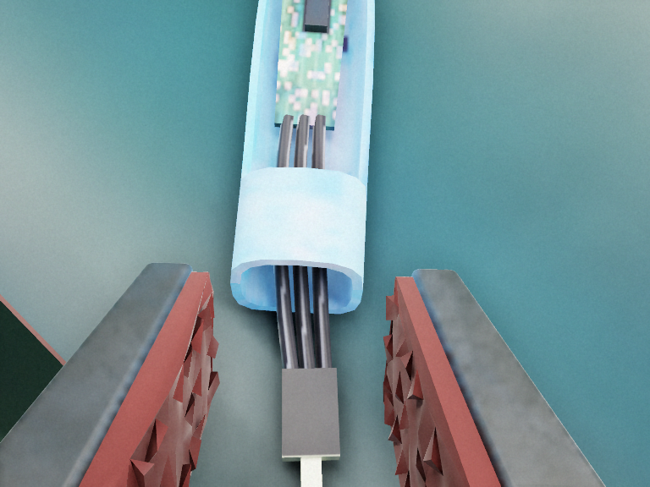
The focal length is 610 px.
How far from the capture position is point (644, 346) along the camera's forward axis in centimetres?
10.0

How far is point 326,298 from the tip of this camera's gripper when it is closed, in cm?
2.1

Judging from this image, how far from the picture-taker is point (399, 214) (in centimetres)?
11.2

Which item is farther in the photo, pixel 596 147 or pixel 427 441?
pixel 596 147

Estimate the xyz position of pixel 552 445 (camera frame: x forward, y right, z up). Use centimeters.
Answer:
(4.1, 1.5, -1.4)

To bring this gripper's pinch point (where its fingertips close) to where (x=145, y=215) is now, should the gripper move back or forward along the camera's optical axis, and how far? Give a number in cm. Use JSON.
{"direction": "forward", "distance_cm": 3.5}

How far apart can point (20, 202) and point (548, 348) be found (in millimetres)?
95

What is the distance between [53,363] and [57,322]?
3.026 feet

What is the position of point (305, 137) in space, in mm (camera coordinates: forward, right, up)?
(111, -3, 19)

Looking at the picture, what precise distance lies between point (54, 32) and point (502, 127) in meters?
0.098

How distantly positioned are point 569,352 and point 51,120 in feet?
0.343

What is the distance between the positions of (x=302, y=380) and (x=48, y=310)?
44mm

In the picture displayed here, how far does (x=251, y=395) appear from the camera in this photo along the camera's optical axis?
3.66 inches

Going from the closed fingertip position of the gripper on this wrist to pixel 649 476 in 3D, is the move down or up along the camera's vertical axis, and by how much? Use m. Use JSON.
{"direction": "down", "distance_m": 0.023}

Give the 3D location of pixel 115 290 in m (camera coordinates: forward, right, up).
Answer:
(0.101, -0.035, -0.008)

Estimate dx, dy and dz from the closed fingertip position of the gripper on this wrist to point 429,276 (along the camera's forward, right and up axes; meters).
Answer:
(-0.004, 0.015, 0.007)

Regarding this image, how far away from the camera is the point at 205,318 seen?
6.4cm

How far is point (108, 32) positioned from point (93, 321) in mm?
70

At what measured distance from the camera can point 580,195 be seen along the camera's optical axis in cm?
11.6

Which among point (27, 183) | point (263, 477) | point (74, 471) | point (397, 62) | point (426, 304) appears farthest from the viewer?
point (397, 62)

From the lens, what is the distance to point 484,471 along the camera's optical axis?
39 mm

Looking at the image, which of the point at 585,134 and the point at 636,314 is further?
the point at 585,134

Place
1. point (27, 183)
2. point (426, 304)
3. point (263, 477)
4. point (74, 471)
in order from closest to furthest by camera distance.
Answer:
1. point (74, 471)
2. point (426, 304)
3. point (263, 477)
4. point (27, 183)

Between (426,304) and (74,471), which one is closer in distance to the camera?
(74,471)

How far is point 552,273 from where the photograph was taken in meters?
0.106

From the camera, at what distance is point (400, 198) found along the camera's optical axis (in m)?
0.114

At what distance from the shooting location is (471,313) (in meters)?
0.061
